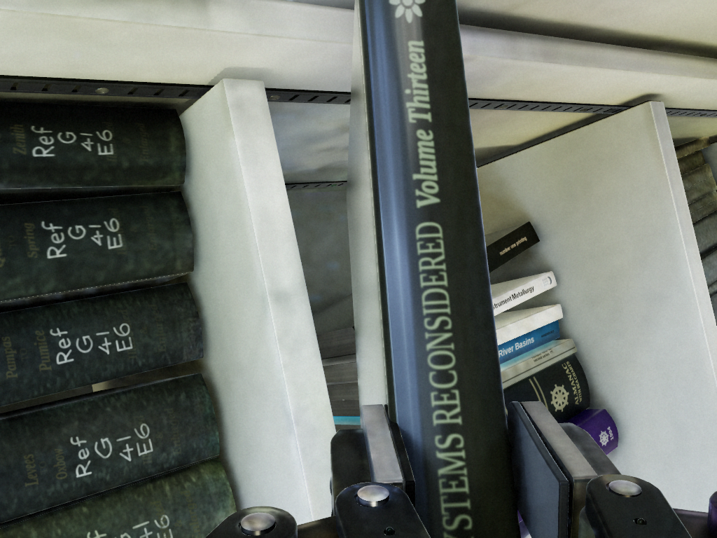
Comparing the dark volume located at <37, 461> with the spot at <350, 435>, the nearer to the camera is the spot at <350, 435>.
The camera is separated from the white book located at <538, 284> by 68.3 cm.
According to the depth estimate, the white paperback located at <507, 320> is 68.4 cm from the camera.
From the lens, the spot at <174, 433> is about 39.6 cm away.
